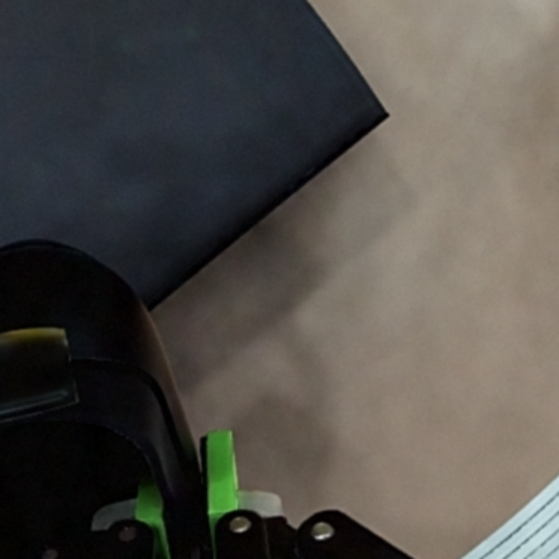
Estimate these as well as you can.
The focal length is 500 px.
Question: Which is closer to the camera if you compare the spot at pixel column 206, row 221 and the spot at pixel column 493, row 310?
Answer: the spot at pixel column 206, row 221

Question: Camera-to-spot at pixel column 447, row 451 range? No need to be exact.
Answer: 36 centimetres

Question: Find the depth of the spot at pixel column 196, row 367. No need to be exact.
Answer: 33 centimetres

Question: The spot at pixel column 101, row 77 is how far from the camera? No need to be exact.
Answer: 22 centimetres

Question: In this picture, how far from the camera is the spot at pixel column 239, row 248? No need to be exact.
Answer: 32 centimetres

